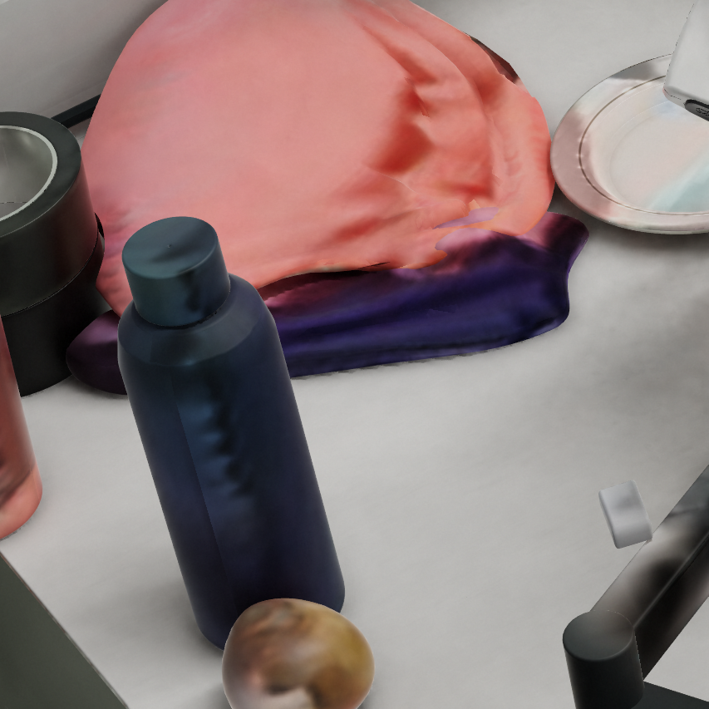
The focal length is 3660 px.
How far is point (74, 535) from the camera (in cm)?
180.7
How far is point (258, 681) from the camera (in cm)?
163.2
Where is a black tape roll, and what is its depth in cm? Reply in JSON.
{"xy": [30, 265], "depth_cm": 185.9}
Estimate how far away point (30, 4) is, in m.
2.020
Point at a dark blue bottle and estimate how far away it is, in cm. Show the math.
Position in the image: (225, 480)
Opposite edges: (153, 482), (305, 436)
Span in the image = √((305 - 153)² + (482 - 436)²) = 159 px
Real span ≈ 7.2 cm
Distance = focal length × real span / span in the image = 3660 × 7.2 / 159 = 165.7 cm
